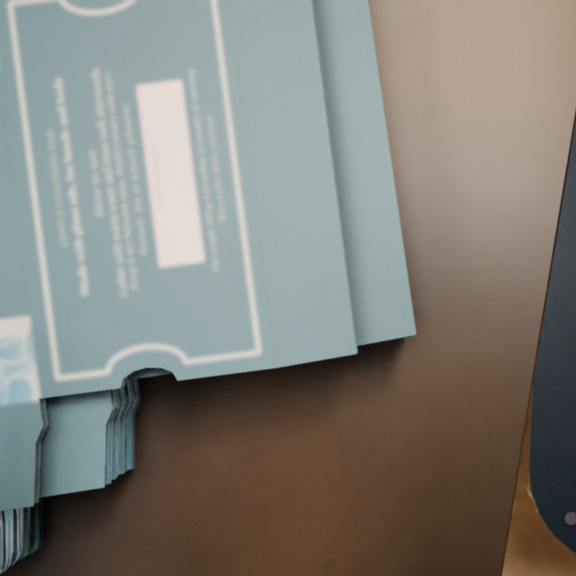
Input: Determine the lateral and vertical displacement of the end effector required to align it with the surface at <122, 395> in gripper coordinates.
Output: The in-plane displacement from the gripper axis to the surface at <122, 395> amounts to 4.6 centimetres to the left and 6.6 centimetres down.
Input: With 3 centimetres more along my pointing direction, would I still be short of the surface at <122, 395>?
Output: Yes.
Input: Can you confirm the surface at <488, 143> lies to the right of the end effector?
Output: Yes.
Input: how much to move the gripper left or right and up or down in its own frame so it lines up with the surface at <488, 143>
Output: Shift 3.4 centimetres to the right and 2.2 centimetres down.
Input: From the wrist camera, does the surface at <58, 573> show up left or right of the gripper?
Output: Left, I think.
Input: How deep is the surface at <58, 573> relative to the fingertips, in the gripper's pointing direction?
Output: About 6.3 centimetres, forward only.
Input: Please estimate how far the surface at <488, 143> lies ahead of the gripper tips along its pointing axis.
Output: 10.7 centimetres along the approach axis.
